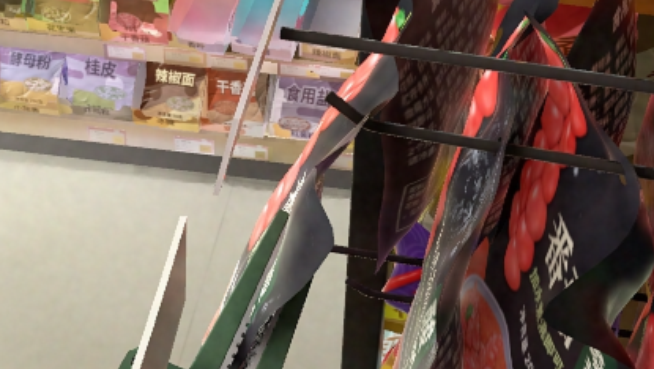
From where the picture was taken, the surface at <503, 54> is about 43 centimetres away.
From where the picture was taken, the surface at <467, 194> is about 41 centimetres away.
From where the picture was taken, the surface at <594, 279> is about 34 centimetres away.
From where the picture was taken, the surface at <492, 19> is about 60 centimetres away.
